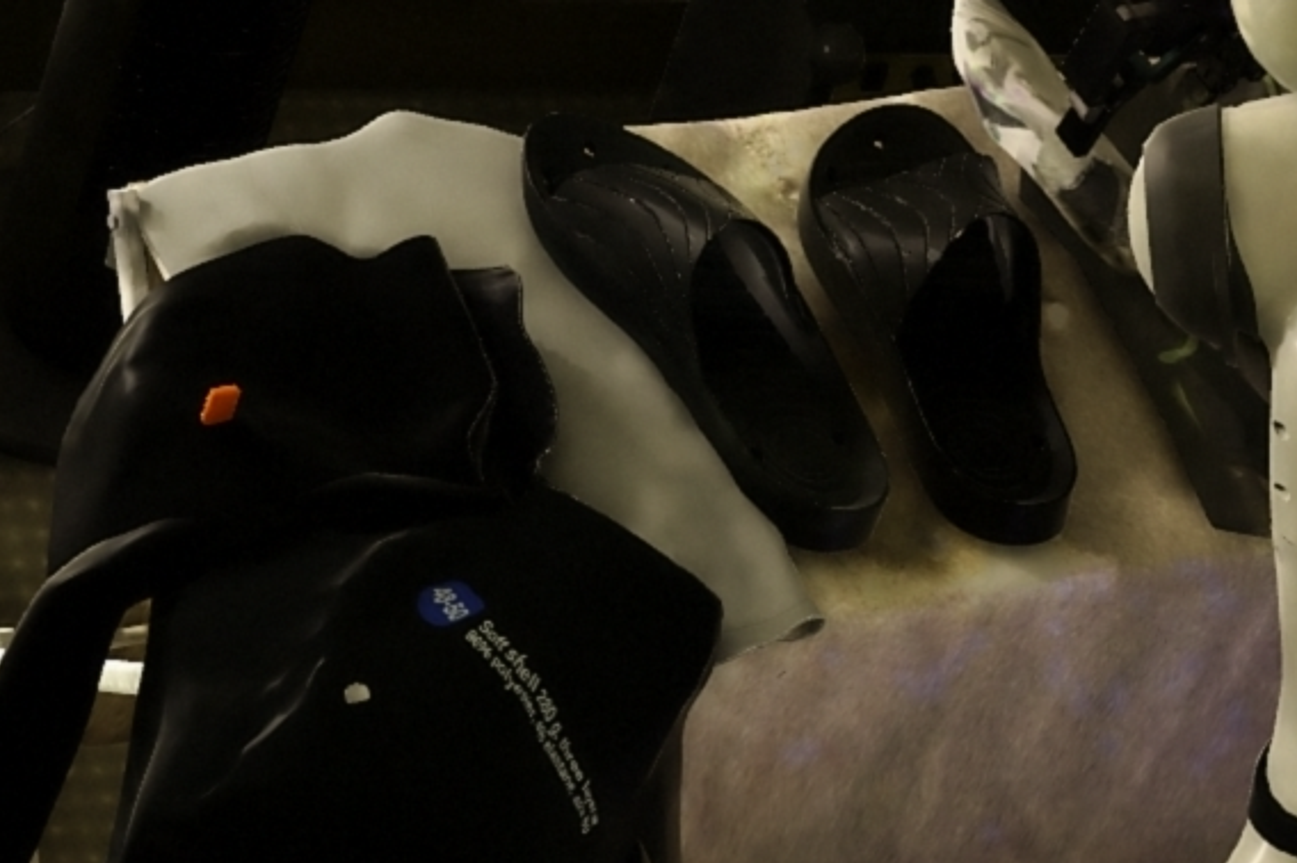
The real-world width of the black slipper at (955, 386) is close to 0.10 m.
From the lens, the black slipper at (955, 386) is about 4.48 m away.
